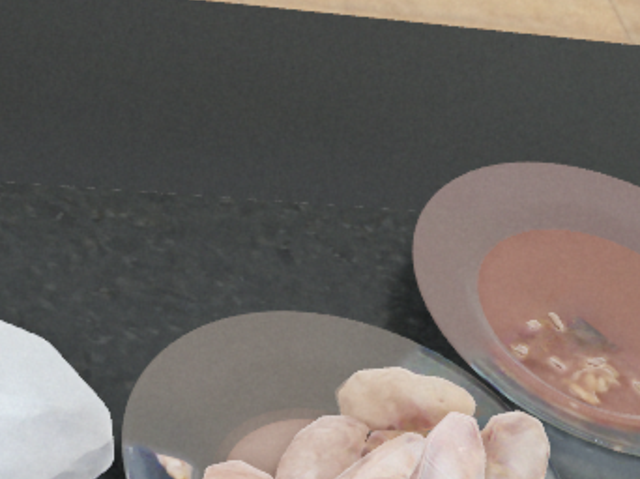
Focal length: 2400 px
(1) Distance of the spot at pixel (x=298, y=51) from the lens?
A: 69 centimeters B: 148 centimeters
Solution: B
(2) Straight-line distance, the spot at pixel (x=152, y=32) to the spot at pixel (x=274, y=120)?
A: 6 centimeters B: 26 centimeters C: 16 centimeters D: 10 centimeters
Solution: D
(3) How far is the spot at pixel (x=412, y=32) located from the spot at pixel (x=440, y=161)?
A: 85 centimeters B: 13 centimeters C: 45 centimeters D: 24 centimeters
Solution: B
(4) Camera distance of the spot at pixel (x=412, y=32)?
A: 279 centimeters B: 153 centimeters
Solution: B
